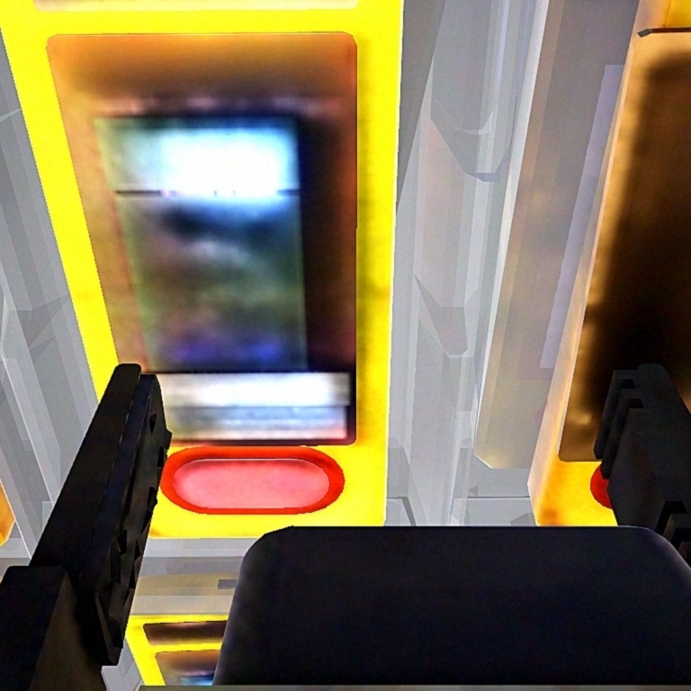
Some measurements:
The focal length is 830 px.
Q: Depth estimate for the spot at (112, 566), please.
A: 9.5 cm
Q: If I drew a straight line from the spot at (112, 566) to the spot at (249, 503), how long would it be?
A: 8.7 cm
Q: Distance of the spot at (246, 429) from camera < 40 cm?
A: Yes
